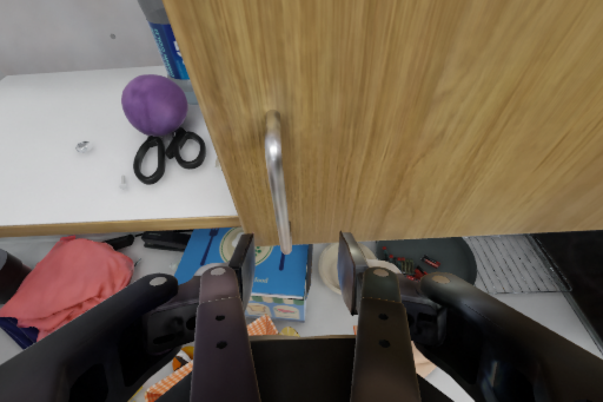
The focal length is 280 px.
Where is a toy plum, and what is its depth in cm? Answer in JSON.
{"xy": [152, 98], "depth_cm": 28.8}
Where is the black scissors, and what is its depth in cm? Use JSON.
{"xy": [184, 136], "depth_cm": 32.0}
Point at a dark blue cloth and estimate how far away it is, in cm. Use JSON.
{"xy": [11, 323], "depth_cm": 69.6}
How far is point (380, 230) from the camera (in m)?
0.236
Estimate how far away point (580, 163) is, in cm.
17.9
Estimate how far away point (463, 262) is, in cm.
74.4
